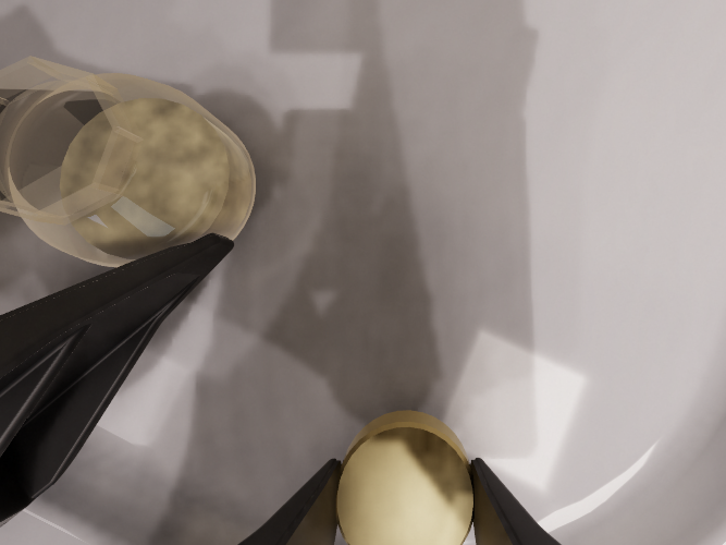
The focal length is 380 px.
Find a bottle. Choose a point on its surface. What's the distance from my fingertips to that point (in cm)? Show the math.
Where the fingertips would meet: pixel (402, 468), depth ≈ 10.5 cm
Bottle: pixel (128, 160), depth ≈ 7.4 cm
Ahead = object depth - fingertip depth = 7.4 - 10.5 = -3.1 cm
Right of the fingertips ≈ -5.3 cm
Down from the fingertips ≈ -8.0 cm
Distance = √(ahead² + right² + down²) = √((-3.1)² + (-5.3)² + (-8.0)²) = 10.1 cm
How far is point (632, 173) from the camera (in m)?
0.14
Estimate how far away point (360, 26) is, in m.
0.15
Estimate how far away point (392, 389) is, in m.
0.13
